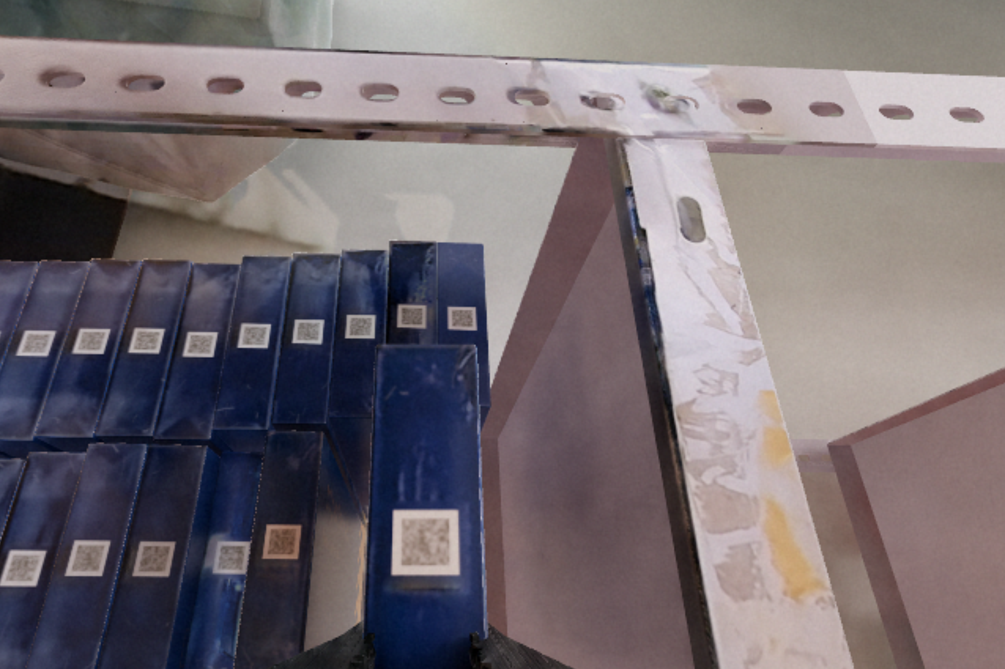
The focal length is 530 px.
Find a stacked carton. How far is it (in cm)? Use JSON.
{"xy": [66, 661], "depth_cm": 20.6}
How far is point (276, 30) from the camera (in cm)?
54.5
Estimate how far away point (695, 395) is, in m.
0.136
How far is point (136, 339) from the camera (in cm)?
26.7
